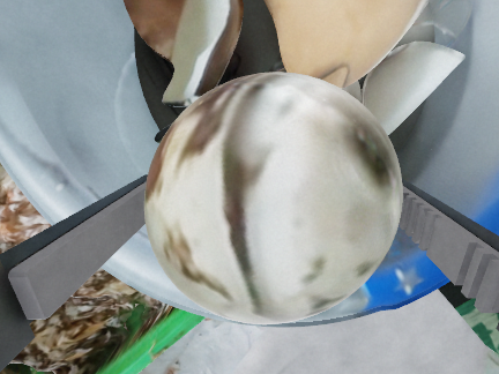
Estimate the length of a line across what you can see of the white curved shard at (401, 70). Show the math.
Physical size ≈ 4.6 cm
Endpoints: (387, 56), (427, 96)
Size in pixels = sqrt((427 - 387)^2 + (96 - 56)^2) = 57 px
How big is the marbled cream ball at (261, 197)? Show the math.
Physical size ≈ 6.8 cm
Endpoints: (144, 197), (403, 197)
Size in pixels = 403 - 144 = 259 px
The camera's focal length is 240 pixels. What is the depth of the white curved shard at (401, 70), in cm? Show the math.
Distance from the camera = focal length * physical size / size in pixels = 240 * 4.6 / 57 = 19.4 cm
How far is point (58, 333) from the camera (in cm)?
27.1
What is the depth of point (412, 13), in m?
0.18
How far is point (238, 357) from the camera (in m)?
0.31
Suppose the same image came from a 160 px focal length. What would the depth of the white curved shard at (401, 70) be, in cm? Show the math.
Distance from the camera = focal length * physical size / size in pixels = 160 * 4.6 / 57 = 12.9 cm
